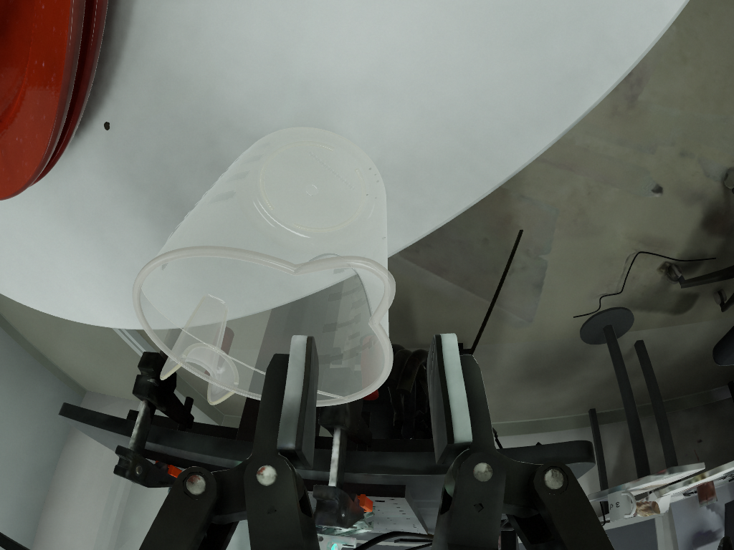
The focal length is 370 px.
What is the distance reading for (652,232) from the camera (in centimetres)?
99.2

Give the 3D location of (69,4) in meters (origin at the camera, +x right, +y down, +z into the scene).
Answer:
(-0.099, -0.090, 0.072)

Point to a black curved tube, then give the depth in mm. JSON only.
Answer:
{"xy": [415, 357], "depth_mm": 423}

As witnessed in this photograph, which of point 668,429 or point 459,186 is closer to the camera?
point 459,186

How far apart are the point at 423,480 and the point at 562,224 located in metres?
1.001

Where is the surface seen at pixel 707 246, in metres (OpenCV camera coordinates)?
(1.273, -0.106, 0.986)

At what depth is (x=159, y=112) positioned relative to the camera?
140mm

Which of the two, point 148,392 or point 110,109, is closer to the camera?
point 110,109

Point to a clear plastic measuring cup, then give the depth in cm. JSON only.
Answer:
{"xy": [302, 233], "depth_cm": 9.0}

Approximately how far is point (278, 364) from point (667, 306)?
5.731ft

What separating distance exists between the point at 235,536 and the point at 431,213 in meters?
0.412

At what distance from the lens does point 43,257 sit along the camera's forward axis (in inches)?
8.95

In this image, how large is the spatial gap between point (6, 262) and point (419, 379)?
0.518m

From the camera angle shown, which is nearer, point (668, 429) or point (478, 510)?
point (478, 510)

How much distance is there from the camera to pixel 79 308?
276 mm

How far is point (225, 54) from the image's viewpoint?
121 millimetres

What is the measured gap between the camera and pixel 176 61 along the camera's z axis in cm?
12.3

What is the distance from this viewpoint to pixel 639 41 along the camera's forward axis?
3.77 inches

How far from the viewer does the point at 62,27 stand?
78 millimetres
